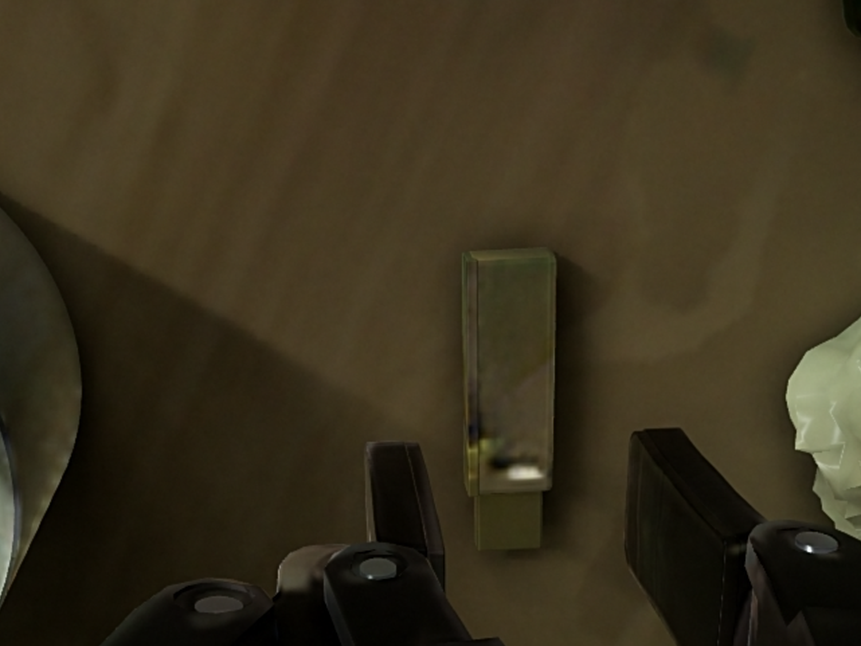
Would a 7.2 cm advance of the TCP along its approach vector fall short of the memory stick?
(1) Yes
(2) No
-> (2)
